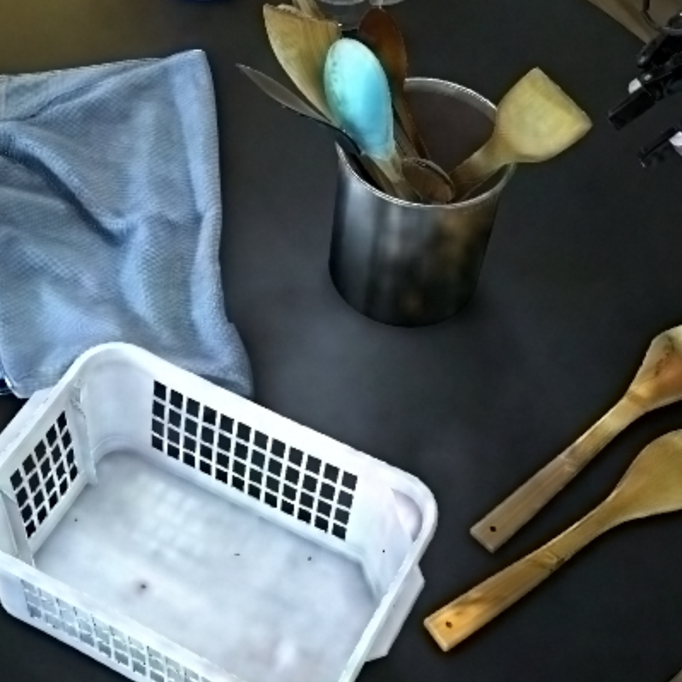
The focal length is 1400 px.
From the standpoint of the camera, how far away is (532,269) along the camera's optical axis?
123.8 cm

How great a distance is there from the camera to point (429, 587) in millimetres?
1036

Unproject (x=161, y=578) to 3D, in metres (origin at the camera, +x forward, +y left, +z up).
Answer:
(1.017, 0.131, -0.173)

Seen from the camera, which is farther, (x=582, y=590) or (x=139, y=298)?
(x=139, y=298)

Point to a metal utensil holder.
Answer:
[412,289]

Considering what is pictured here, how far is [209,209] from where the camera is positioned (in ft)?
3.987

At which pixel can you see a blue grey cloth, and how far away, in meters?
(72, 219), 1.216 meters

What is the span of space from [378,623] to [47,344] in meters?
0.388

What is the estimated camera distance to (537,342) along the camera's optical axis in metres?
1.187

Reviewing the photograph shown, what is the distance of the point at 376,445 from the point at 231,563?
0.512 ft

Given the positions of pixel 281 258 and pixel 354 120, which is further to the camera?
pixel 281 258

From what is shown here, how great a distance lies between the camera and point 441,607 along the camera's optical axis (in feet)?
3.368

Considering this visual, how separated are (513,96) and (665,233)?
32.2cm

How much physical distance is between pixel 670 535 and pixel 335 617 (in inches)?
10.62

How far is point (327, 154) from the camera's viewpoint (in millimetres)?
1304

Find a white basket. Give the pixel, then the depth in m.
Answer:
(125, 588), 1.010 m

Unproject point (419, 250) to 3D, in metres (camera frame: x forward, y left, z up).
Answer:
(1.102, -0.062, 0.071)

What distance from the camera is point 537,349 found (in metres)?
1.183

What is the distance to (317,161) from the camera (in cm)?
129.7
